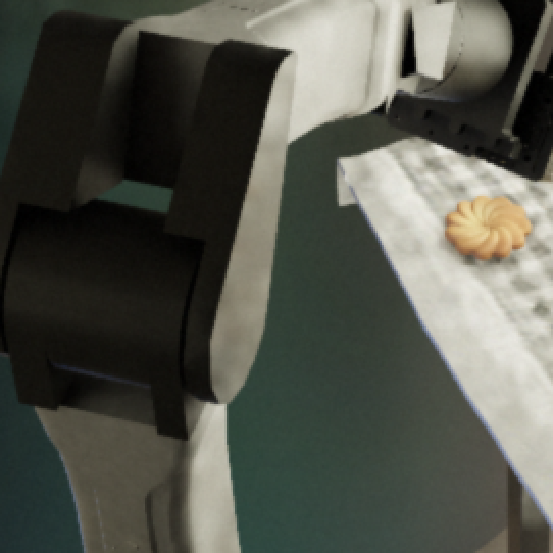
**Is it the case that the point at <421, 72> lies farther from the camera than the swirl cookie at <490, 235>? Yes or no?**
no

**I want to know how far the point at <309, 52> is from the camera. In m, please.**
Estimated at 1.07 metres.

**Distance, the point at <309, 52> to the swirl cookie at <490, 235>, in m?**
~0.47 metres

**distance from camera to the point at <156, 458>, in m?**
Somewhere near 1.01 metres.

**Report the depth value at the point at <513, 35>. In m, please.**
1.32 metres or so.

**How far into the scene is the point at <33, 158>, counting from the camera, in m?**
Estimated at 0.97 metres.

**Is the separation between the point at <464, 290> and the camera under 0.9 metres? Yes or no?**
no

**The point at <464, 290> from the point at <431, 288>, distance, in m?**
~0.02 metres

